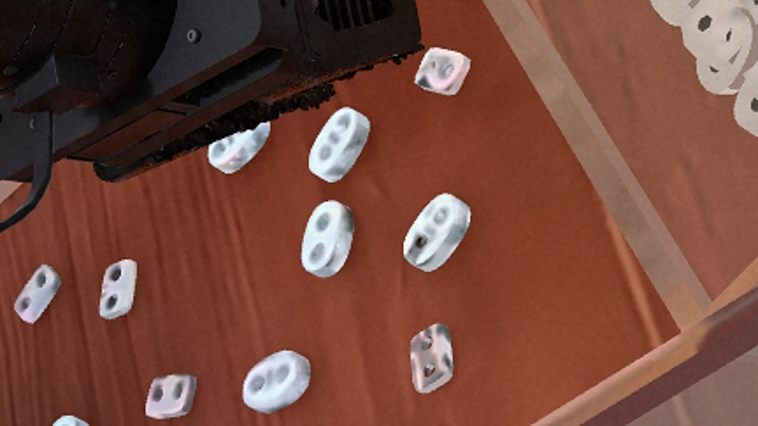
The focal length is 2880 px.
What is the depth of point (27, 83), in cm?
69.0
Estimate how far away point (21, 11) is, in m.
0.673
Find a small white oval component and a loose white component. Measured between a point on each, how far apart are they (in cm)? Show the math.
Small white oval component: at (267, 379), depth ≈ 82.2 cm
Loose white component: at (443, 74), depth ≈ 83.2 cm
Gap across the image ≈ 10.0 cm
Depth gap = 83.2 - 82.2 = 1.0 cm
Straight-line distance = √(gap across the image² + depth gap²) = √(10.0² + 1.0²) = 10.0 cm
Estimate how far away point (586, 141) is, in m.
0.613
